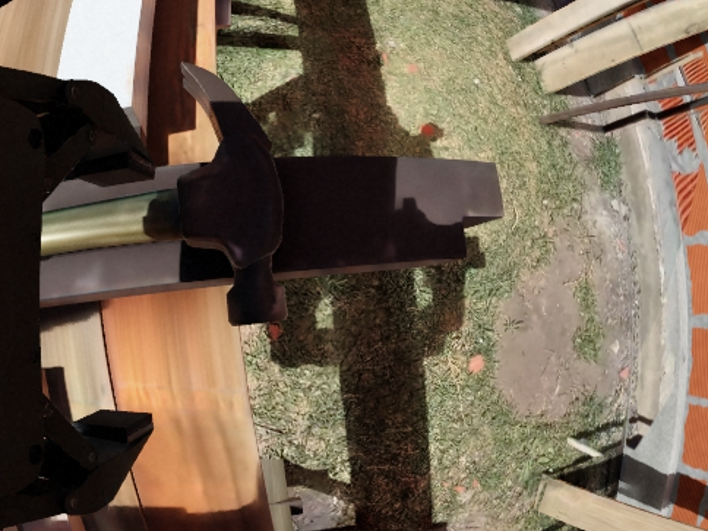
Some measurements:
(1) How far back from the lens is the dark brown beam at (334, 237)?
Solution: 216 millimeters
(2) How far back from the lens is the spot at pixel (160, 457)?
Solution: 233 millimeters
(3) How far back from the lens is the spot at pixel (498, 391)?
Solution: 1106 millimeters
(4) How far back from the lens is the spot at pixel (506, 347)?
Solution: 1124 millimeters
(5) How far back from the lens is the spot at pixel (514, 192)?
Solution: 1210 millimeters
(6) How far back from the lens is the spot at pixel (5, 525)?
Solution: 50 millimeters
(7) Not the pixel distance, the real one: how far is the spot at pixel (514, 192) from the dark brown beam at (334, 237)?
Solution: 1148 millimeters
